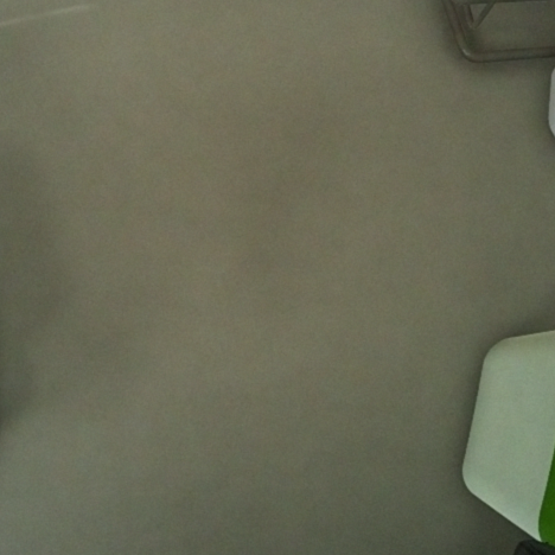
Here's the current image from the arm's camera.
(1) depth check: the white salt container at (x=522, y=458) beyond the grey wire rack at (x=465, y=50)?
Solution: no
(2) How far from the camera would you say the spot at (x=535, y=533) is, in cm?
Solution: approximately 14.5 centimeters
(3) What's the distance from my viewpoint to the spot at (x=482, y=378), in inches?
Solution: approximately 8.2 inches
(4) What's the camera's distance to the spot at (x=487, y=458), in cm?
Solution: approximately 18.6 centimeters
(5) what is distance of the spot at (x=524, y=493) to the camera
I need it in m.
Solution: approximately 0.153 meters
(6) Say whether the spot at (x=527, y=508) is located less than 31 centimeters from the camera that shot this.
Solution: yes
